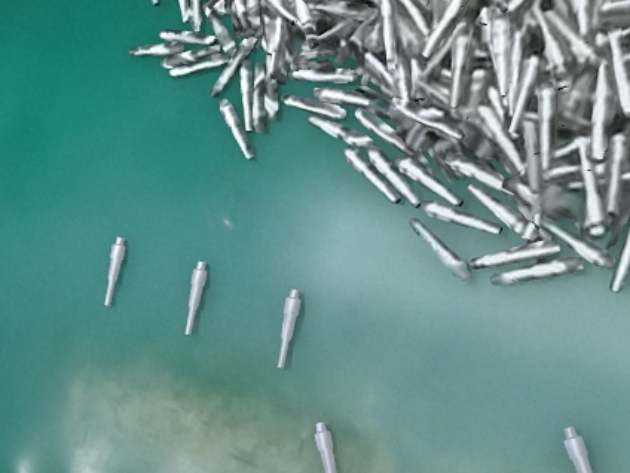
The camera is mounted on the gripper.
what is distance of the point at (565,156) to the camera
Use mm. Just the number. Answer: 252
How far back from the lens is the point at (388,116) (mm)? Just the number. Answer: 284
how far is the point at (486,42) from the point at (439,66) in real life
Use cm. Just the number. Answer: 1.6
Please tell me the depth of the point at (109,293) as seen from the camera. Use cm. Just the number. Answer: 32.6
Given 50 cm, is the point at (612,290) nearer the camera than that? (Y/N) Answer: Y
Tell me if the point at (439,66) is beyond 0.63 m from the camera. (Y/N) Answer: N
